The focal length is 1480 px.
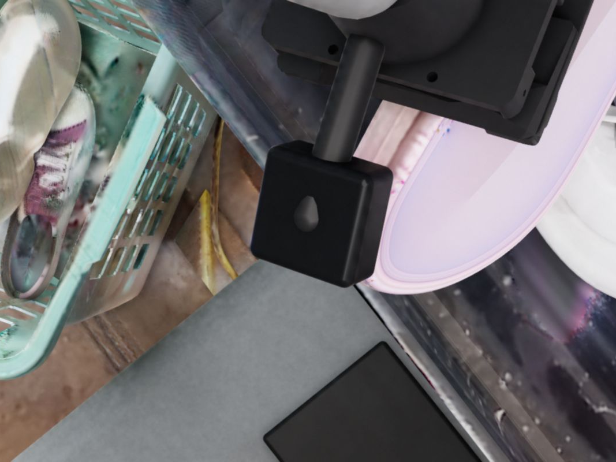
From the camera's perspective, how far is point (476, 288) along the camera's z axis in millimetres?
779

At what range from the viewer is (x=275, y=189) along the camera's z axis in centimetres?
51.4

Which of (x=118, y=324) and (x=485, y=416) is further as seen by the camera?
(x=118, y=324)

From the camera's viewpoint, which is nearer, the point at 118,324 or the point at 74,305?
the point at 74,305

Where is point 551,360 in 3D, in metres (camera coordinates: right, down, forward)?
(0.128, 0.068, 0.776)

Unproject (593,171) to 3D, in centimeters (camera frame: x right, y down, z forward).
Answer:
(14.8, -3.1, 76.7)

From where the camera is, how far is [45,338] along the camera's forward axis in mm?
1200

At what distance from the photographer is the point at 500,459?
0.745 meters

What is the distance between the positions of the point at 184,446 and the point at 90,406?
0.103 m

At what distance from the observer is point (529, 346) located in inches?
30.56

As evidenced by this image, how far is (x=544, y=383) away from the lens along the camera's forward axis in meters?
0.772

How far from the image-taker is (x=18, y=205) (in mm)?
1418

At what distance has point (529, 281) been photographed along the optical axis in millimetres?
793

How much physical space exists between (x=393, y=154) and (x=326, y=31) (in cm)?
5.7

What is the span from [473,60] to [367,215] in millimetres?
68

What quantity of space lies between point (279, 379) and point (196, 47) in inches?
26.53

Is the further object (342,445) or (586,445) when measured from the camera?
(342,445)

